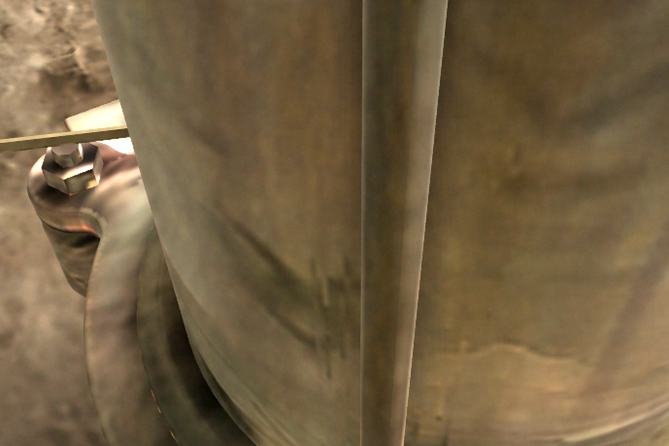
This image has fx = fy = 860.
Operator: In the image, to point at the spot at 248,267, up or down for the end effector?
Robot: up
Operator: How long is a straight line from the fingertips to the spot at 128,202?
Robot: ~11.1 centimetres
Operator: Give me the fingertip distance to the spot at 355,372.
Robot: ~1.7 centimetres
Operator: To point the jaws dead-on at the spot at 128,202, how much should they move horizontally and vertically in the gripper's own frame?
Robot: left: 4.7 centimetres, then down: 1.7 centimetres
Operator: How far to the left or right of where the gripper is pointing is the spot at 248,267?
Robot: left: 1.1 centimetres
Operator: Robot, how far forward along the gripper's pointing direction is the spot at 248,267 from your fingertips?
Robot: ~1.8 centimetres
